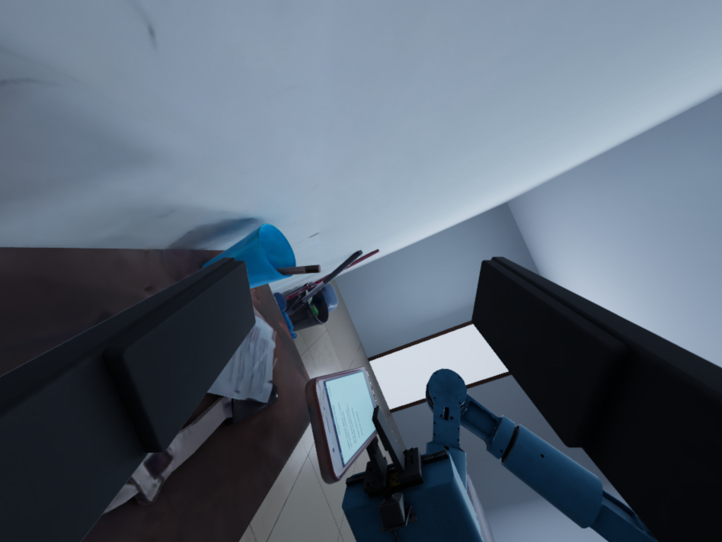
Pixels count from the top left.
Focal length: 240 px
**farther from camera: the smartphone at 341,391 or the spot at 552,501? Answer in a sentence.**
The spot at 552,501 is farther.

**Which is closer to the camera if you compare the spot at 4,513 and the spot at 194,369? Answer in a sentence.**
That's the spot at 4,513.

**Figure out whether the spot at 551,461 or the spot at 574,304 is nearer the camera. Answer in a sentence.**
The spot at 574,304 is in front.

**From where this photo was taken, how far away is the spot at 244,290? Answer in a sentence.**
It's about 2.9 inches away.

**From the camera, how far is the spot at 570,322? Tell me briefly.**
Looks like 1.7 inches.

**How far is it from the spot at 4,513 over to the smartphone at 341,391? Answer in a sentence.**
I'd say 9.8 inches.

